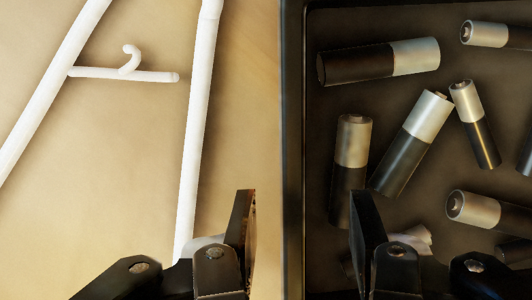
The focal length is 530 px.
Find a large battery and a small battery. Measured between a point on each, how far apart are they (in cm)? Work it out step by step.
Large battery: pixel (416, 62), depth ≈ 21.7 cm
Small battery: pixel (471, 105), depth ≈ 23.0 cm
Gap in the image plane ≈ 3.2 cm
Depth gap = 23.0 − 21.7 = 1.3 cm
Straight-line distance = √(gap in the image plane² + depth gap²) = √(3.2² + 1.3²) = 3.5 cm
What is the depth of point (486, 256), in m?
0.137
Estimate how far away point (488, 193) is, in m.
0.256
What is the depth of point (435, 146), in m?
0.244
